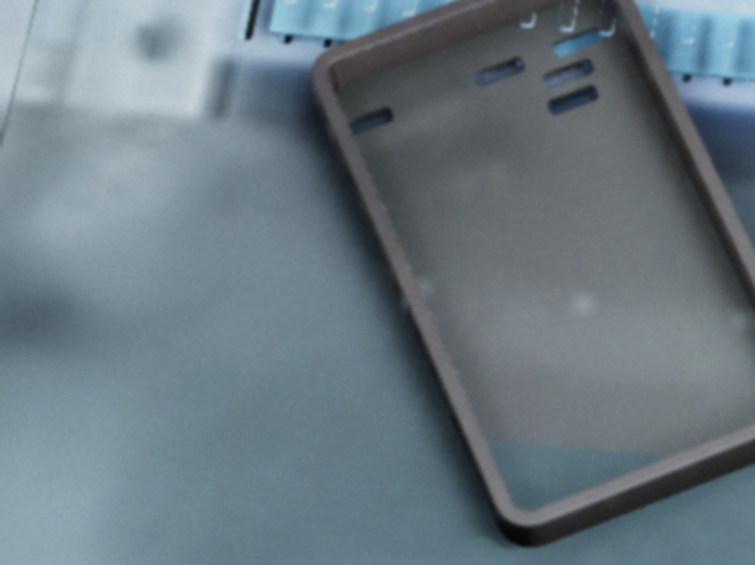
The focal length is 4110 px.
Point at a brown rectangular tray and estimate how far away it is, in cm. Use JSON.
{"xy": [601, 268], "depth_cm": 107.9}
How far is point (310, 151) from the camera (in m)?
1.104
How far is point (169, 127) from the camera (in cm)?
110.9
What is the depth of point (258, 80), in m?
1.116
